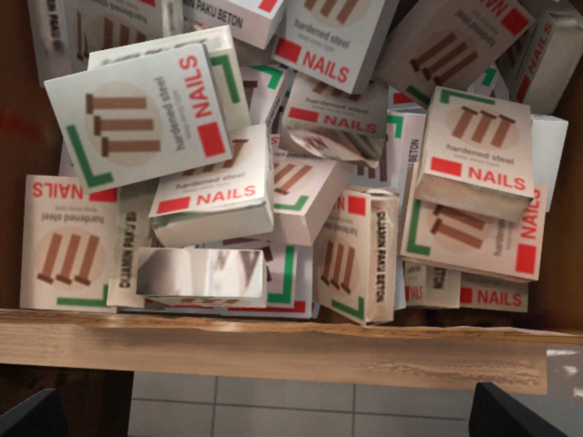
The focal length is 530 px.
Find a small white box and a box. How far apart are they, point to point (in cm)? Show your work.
Small white box: at (142, 101), depth ≈ 30.4 cm
Box: at (481, 169), depth ≈ 32.9 cm
Difference across the image ≈ 20.6 cm
Depth difference = 32.9 - 30.4 = 2.5 cm
Total distance = √(difference across the image² + depth difference²) = √(20.6² + 2.5²) = 20.8 cm
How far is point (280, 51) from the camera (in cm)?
37.1
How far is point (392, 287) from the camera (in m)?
0.369
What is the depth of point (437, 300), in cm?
37.2
